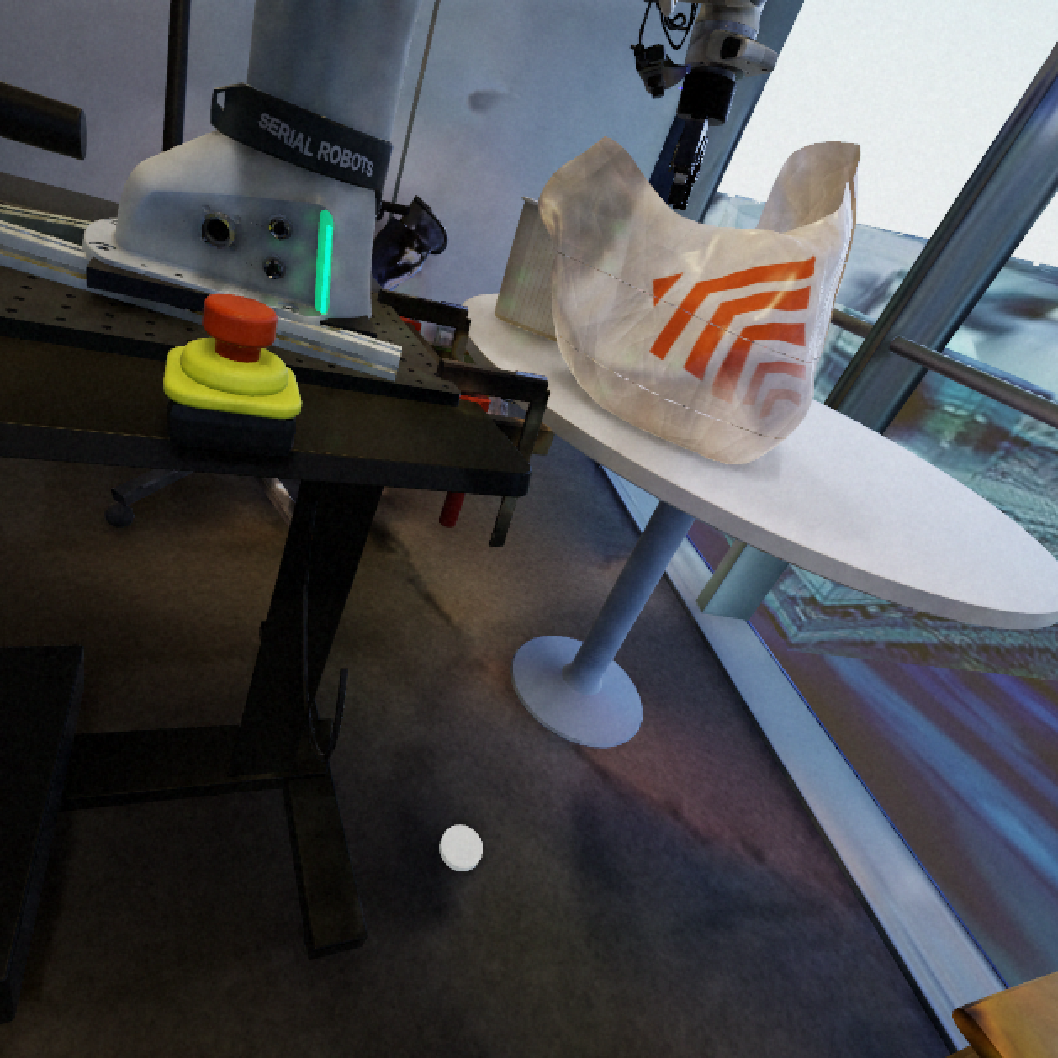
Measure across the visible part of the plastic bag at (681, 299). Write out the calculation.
True size ≈ 32.1 cm
Opposite edges: (551, 297), (834, 303)
Apparent size = √((834 − 551)² + (303 − 297)²) = 283 px
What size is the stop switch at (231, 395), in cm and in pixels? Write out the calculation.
True size ≈ 8.8 cm
Opposite edges: (225, 450), (243, 296)
Apparent size = √((243 − 225)² + (450 − 296)²) = 155 px
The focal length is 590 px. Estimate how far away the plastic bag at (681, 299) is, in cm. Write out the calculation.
Depth = focal length × true size ÷ apparent size = 590 × 32.1 ÷ 283 = 66.9 cm
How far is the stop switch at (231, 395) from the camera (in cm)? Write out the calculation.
Depth = focal length × true size ÷ apparent size = 590 × 8.8 ÷ 155 = 33.5 cm
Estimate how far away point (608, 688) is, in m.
1.392
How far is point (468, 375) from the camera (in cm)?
54.8
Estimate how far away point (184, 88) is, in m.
0.666
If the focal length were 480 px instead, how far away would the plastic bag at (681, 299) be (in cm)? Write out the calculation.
Depth = focal length × true size ÷ apparent size = 480 × 32.1 ÷ 283 = 54.4 cm
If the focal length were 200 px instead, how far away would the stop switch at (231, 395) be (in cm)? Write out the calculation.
Depth = focal length × true size ÷ apparent size = 200 × 8.8 ÷ 155 = 11.4 cm
